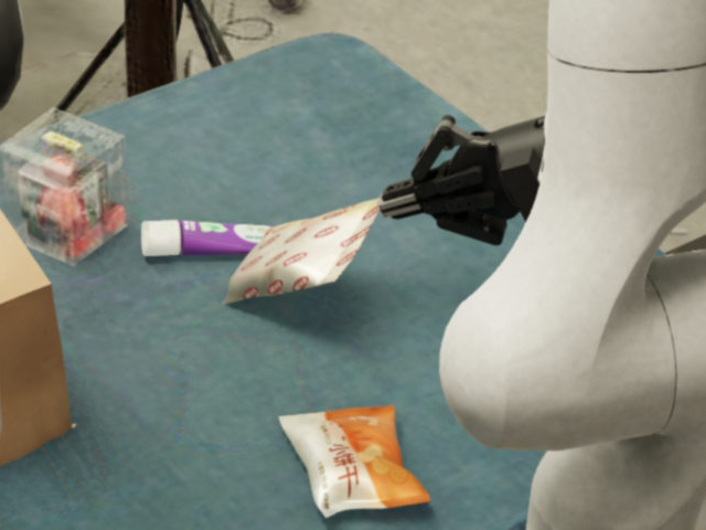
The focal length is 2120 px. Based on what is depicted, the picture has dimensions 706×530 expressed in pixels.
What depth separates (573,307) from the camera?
126.2cm

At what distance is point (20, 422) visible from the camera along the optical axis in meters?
1.714

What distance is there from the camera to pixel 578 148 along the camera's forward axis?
1.253m

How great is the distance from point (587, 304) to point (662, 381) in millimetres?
73

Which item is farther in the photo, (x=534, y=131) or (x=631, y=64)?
(x=534, y=131)

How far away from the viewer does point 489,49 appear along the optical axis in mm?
3811

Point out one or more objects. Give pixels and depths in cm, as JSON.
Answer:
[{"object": "orange snack bag", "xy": [340, 458], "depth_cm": 170.5}, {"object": "clear plastic box", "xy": [56, 161], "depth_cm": 191.0}]

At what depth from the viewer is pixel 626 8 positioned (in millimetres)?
1211

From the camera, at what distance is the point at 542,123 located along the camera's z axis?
5.827 feet

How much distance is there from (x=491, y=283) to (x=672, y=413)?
0.137m

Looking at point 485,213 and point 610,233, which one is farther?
point 485,213

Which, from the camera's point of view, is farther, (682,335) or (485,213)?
(485,213)

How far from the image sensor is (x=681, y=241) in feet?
10.987

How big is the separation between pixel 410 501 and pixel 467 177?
29.0cm

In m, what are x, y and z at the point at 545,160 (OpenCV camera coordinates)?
(0.117, -0.063, 1.291)

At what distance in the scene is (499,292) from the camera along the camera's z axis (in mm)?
1288

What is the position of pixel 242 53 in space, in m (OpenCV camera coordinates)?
(-0.196, -0.374, 3.757)

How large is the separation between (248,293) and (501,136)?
27.5cm
